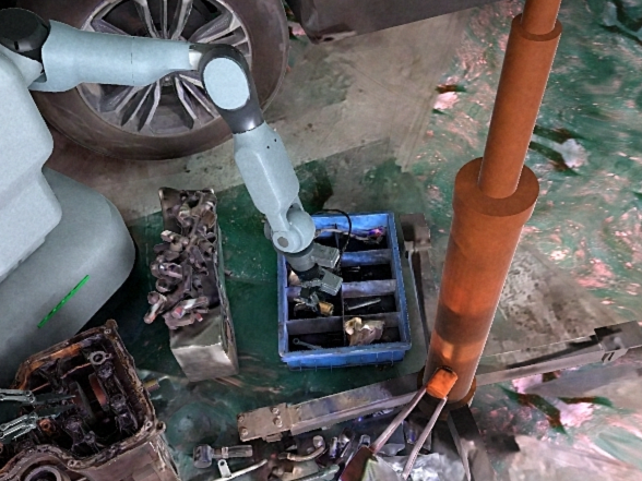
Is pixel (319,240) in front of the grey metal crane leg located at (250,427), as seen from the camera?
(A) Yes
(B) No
(B) No
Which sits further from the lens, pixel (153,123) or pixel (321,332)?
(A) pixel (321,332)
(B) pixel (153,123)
(B) pixel (153,123)
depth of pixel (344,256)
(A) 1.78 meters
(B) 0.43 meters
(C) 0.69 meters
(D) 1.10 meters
(A) 1.78 meters
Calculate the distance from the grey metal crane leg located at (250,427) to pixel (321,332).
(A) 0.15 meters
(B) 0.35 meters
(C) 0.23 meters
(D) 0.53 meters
(B) 0.35 meters
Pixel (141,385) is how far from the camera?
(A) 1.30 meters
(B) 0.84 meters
(A) 1.30 meters
